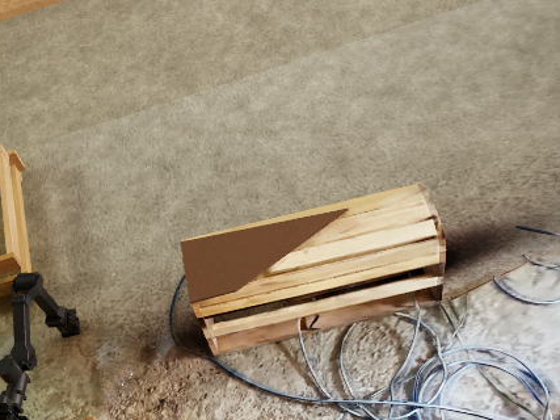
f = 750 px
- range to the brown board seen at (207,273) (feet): 7.4
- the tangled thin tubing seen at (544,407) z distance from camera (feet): 7.5
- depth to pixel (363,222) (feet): 7.6
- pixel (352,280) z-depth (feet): 7.7
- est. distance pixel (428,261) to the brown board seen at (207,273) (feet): 2.2
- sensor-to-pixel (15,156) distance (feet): 10.2
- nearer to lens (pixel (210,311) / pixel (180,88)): pixel (210,311)
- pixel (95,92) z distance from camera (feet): 11.4
